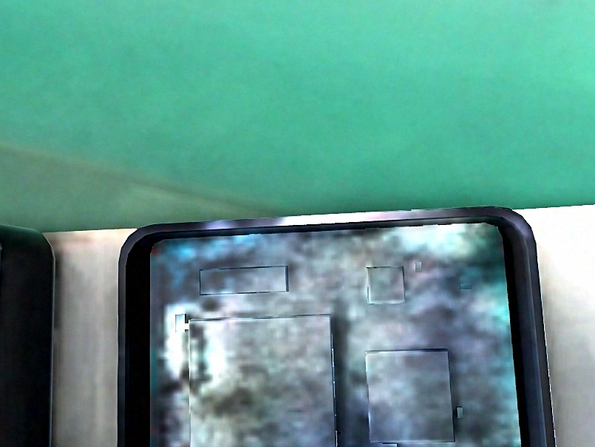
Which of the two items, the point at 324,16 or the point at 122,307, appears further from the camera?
the point at 324,16

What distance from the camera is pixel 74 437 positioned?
0.09 metres

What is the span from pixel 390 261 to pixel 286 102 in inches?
1.89

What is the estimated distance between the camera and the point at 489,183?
0.279 ft

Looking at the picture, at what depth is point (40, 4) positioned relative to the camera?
10.7cm

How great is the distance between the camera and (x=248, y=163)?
94 millimetres

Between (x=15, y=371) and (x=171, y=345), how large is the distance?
0.106 ft

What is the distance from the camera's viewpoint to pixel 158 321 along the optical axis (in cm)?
7.6

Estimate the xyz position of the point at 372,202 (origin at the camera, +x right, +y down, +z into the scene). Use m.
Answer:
(0.018, -0.005, 0.088)

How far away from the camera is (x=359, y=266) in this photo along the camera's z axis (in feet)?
0.23

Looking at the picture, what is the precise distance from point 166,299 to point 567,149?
0.307 feet

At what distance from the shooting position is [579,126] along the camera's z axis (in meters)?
0.08

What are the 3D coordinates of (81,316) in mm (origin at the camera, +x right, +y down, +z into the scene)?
(-50, 22, 91)

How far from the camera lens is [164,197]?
0.313ft

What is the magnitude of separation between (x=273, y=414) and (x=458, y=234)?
4.8cm

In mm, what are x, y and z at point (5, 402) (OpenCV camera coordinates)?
(-56, 35, 75)

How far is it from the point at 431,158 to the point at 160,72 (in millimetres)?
71

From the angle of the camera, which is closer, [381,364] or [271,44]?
[381,364]

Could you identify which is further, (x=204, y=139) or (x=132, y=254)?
(x=204, y=139)

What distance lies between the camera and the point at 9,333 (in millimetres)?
78
